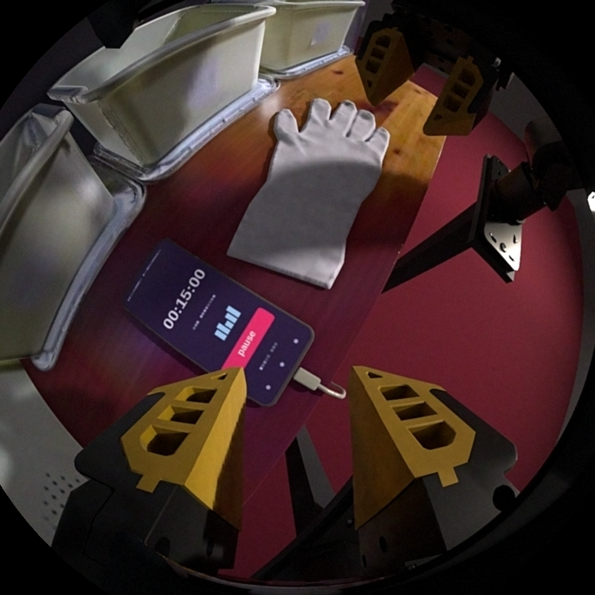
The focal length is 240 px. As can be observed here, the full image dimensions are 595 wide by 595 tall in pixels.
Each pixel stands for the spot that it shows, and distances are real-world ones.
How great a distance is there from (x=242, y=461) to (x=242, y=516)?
0.02 meters

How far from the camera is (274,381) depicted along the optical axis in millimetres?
177

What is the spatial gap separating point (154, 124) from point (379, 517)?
11.59 inches

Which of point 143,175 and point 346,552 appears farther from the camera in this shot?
point 143,175

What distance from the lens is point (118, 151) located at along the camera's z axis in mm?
188

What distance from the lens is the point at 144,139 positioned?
16.2 centimetres

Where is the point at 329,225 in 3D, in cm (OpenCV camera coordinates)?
(2.9, -6.4, 20.9)

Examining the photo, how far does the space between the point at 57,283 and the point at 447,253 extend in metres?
0.54

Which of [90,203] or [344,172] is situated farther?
[344,172]

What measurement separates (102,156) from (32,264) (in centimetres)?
19.5

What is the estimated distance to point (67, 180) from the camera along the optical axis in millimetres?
109

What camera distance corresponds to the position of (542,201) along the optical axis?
16.0cm

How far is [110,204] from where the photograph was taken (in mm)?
173

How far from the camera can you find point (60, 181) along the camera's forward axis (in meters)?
0.10

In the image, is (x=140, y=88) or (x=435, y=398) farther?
(x=140, y=88)

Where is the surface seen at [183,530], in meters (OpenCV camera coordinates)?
(-0.021, 0.043, 0.026)

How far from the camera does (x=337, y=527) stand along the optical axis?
136 millimetres
